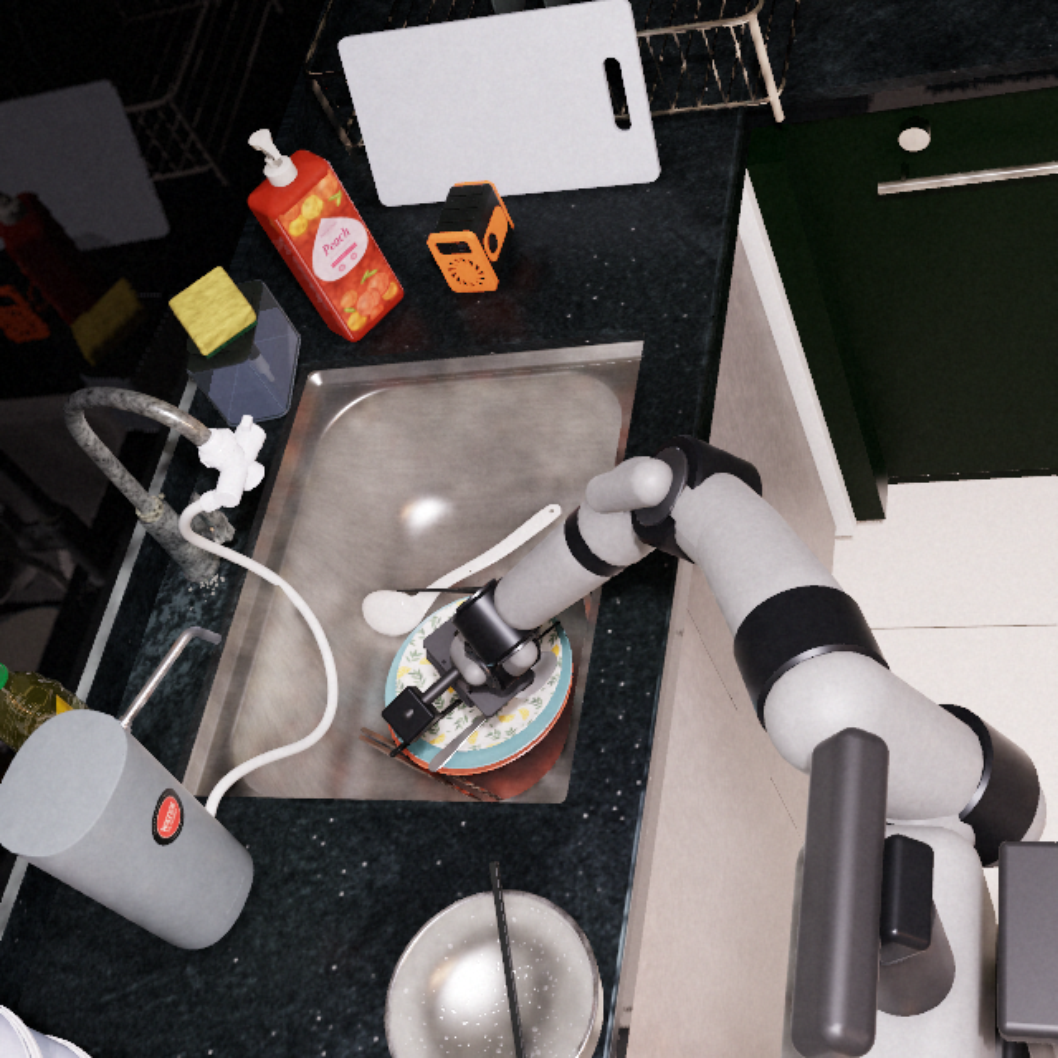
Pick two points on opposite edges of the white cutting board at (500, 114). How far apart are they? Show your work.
Actual size ~ 21.0 cm
Edges: (486, 16), (512, 195)
Size in the image = sqrt((512 - 486)**2 + (195 - 16)**2) = 181 px
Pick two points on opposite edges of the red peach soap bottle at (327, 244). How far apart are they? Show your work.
Actual size ~ 9.7 cm
Edges: (291, 269), (363, 222)
Size in the image = sqrt((363 - 291)**2 + (269 - 222)**2) = 86 px
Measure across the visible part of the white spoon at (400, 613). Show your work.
Actual size ~ 5.1 cm
Edges: (400, 634), (401, 593)
Size in the image = sqrt((401 - 400)**2 + (634 - 593)**2) = 41 px
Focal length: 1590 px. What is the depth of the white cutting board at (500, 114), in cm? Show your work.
Depth = focal length * actual size / size in the image = 1590 * 21.0 / 181 = 184.5 cm
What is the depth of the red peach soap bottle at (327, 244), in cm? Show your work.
Depth = focal length * actual size / size in the image = 1590 * 9.7 / 86 = 179.3 cm
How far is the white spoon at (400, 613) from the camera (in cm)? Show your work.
Depth = focal length * actual size / size in the image = 1590 * 5.1 / 41 = 197.8 cm
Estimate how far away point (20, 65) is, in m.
1.586
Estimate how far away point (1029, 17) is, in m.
1.783
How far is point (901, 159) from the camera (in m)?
1.921
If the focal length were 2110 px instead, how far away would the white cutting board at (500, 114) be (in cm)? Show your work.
Depth = focal length * actual size / size in the image = 2110 * 21.0 / 181 = 244.8 cm
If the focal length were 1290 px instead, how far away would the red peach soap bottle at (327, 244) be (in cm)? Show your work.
Depth = focal length * actual size / size in the image = 1290 * 9.7 / 86 = 145.5 cm
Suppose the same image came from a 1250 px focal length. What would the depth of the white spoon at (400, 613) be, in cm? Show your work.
Depth = focal length * actual size / size in the image = 1250 * 5.1 / 41 = 155.5 cm
